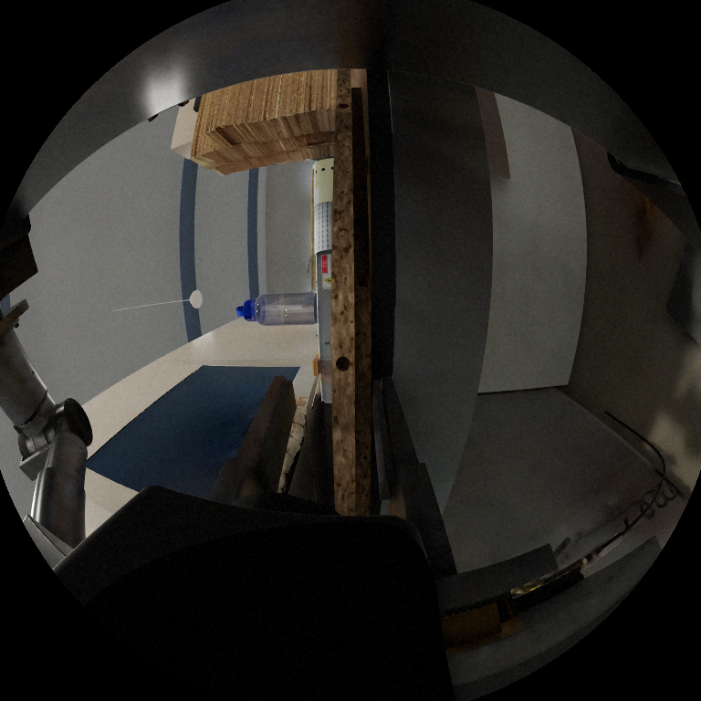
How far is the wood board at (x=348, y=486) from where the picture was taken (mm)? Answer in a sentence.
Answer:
From the lens, the wood board at (x=348, y=486) is about 90 millimeters away.
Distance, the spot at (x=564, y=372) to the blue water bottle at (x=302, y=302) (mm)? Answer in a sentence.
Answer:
From the spot at (x=564, y=372) to the blue water bottle at (x=302, y=302) it is 1074 millimeters.
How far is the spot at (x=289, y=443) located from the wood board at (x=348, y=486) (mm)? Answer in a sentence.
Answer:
The direct distance between the spot at (x=289, y=443) and the wood board at (x=348, y=486) works out to 540 millimeters.
